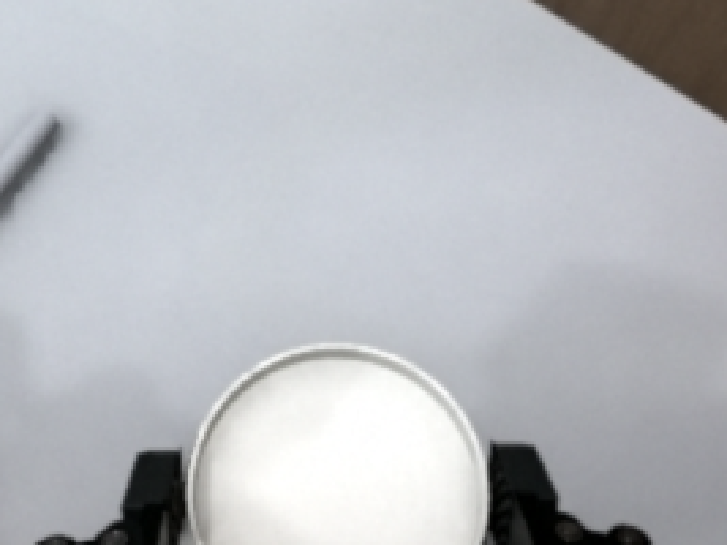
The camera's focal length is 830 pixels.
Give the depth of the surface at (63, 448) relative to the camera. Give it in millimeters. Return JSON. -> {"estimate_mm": 258}
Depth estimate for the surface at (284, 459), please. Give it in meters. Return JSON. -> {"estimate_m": 0.171}
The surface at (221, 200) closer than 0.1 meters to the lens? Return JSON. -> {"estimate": false}
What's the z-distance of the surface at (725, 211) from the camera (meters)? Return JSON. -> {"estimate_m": 0.326}
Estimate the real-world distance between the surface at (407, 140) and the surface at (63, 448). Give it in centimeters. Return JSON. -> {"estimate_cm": 17.0}
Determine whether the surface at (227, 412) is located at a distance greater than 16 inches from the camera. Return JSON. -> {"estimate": false}
